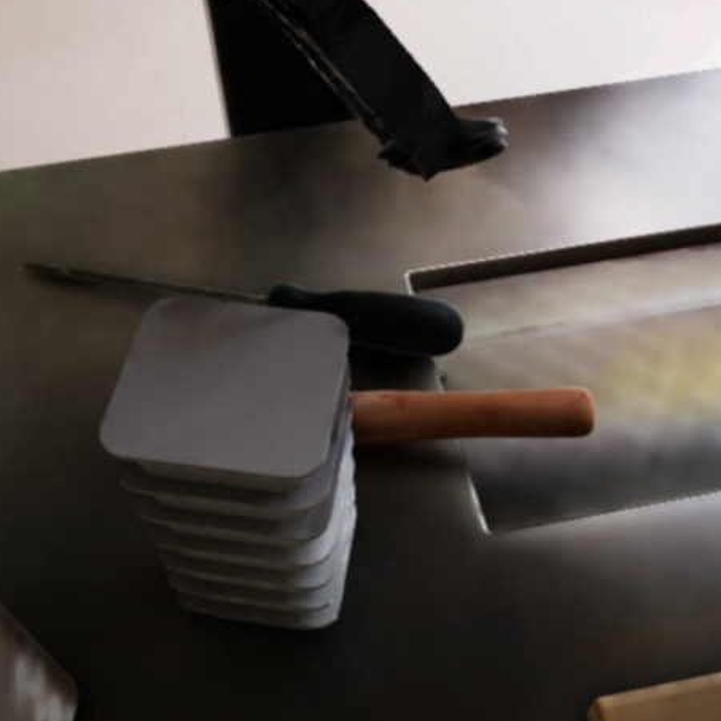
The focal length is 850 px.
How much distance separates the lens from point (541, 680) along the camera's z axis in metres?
0.358

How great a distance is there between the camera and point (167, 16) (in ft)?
7.040

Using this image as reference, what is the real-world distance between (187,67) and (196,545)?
1893mm

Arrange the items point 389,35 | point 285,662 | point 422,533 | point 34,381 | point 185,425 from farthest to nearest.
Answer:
point 34,381
point 422,533
point 285,662
point 389,35
point 185,425

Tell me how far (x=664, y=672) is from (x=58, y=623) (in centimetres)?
27.0

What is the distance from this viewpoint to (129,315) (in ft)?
1.609

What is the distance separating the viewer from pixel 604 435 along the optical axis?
46.3 centimetres

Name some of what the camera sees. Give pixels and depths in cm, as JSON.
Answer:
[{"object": "hammer", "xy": [427, 413], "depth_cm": 41.2}]

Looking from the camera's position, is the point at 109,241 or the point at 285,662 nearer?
the point at 285,662

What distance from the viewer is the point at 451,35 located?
207.1cm

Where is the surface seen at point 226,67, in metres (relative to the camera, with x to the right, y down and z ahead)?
(-0.134, -0.292, 0.864)

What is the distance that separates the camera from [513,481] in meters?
0.449

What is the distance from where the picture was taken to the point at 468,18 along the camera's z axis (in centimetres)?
211.6

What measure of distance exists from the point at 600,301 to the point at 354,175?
178 mm

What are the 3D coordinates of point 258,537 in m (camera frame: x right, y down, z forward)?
(-0.037, 0.063, 0.300)

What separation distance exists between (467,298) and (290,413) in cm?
26.6

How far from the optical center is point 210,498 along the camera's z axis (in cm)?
27.2

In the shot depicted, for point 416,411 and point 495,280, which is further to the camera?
point 495,280
